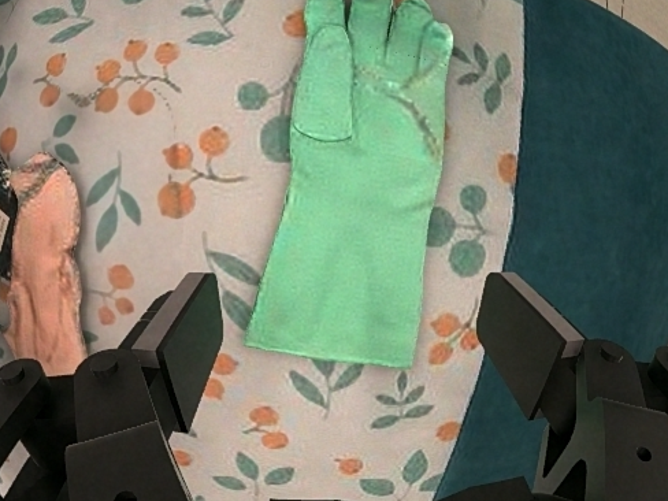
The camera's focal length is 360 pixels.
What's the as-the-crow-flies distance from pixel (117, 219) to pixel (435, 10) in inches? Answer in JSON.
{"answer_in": 11.7}

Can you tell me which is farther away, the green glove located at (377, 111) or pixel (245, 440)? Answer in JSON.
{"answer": "pixel (245, 440)"}

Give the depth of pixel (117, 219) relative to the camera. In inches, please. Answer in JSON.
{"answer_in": 9.4}

